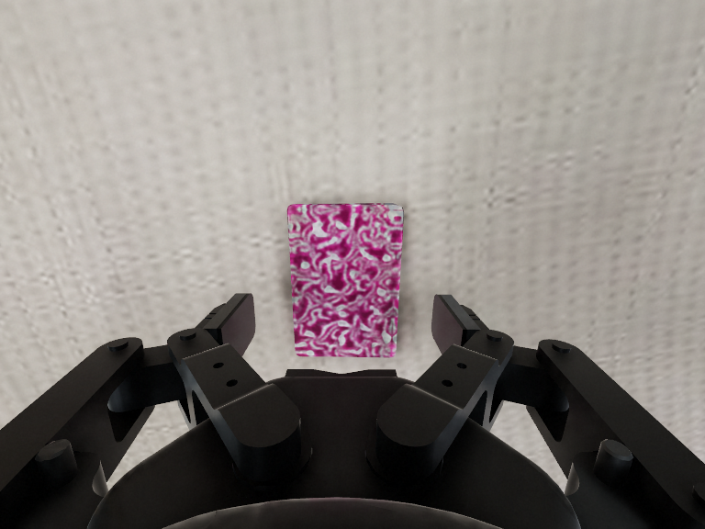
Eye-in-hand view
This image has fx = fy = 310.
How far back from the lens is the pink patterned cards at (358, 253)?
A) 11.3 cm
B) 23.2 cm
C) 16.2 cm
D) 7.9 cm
C
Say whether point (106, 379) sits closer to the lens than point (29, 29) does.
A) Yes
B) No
A
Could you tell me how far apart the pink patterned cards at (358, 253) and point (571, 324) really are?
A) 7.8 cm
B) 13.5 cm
B
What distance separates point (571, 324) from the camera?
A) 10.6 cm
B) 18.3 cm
B
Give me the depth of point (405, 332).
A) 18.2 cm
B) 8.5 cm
A
